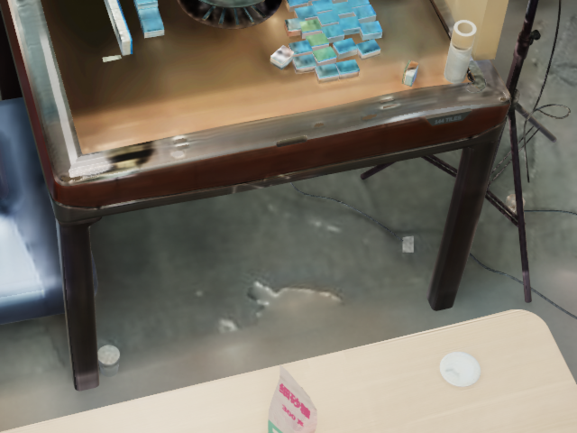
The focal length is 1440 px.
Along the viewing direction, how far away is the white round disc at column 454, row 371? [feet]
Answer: Close to 9 ft.
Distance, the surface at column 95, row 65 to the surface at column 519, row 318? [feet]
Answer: My estimate is 3 ft.
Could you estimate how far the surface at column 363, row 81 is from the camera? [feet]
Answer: Its depth is about 10 ft.
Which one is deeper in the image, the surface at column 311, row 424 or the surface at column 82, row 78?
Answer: The surface at column 82, row 78, by depth.
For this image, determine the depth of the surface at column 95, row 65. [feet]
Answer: 10 ft from the camera.
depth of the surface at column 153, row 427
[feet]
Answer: Around 8 ft.
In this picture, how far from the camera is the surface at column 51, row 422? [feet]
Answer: Looks like 8 ft.
